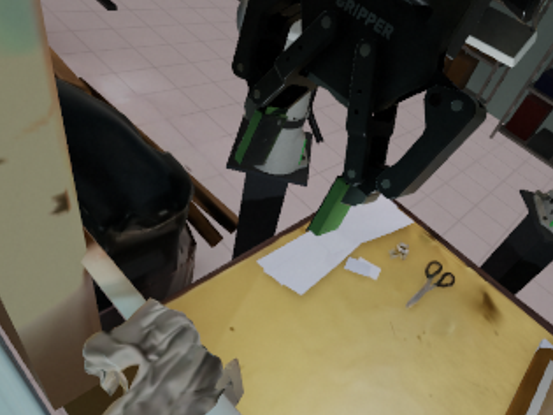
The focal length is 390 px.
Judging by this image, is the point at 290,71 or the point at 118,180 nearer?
the point at 290,71

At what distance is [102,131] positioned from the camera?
3.274 feet

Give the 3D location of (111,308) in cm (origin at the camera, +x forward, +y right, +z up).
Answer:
(112.2, -41.9, -27.2)

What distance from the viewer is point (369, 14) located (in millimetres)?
178

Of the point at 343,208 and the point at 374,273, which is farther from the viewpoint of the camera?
the point at 374,273

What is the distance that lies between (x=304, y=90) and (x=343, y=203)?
0.240ft

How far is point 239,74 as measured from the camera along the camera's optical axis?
232mm

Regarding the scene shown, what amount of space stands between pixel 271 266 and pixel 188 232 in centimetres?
65.2

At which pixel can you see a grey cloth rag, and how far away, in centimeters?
(164, 343), 30.0 centimeters

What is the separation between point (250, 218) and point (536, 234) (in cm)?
93.3

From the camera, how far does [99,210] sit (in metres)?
0.966

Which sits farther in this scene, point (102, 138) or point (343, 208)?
point (102, 138)

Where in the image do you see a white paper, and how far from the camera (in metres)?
(301, 275), 0.800 metres

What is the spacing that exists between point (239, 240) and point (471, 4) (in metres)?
1.172

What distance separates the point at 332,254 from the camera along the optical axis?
0.858 m

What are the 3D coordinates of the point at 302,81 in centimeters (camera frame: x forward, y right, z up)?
(21.8, 1.7, 6.8)

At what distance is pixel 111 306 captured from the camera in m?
1.121

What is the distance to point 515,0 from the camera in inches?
7.80

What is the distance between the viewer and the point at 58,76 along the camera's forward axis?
4.307 feet
